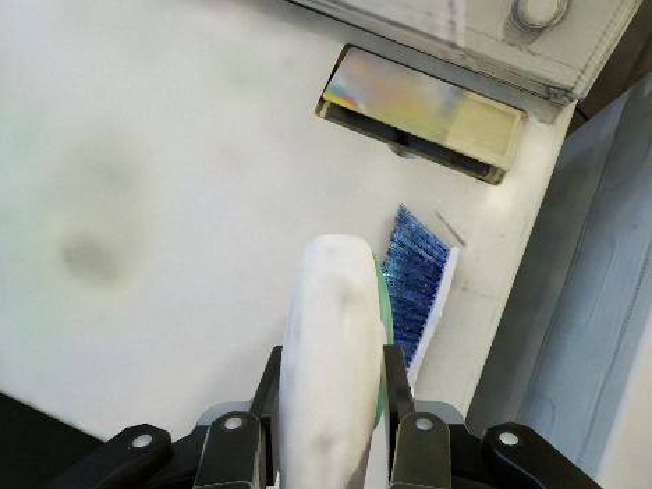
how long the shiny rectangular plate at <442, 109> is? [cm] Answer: 21.6 cm
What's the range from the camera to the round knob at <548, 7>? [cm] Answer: 41.9 cm
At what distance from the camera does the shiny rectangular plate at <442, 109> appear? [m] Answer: 0.501 m
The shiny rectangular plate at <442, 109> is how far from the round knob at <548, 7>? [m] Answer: 0.140 m
